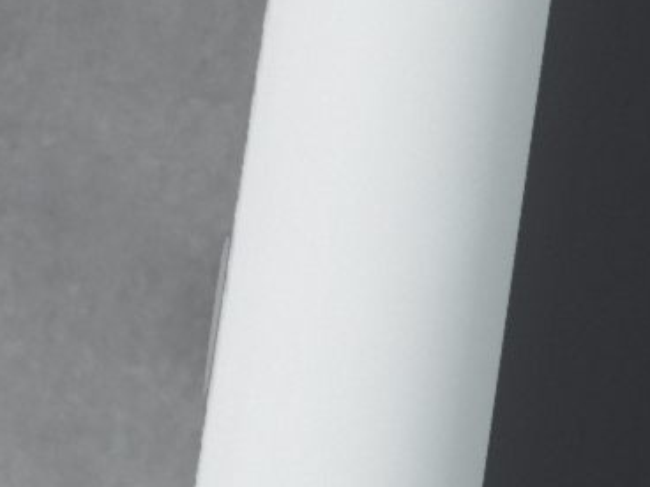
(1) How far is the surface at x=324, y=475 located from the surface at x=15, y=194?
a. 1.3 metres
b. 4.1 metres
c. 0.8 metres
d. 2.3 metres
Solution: a
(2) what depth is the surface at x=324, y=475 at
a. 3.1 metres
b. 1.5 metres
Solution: a
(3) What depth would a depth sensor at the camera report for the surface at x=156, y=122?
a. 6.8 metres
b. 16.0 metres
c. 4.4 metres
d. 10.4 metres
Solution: c
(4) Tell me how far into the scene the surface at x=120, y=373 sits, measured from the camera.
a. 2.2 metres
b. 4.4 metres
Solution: b
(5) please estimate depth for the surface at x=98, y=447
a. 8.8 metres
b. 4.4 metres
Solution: b
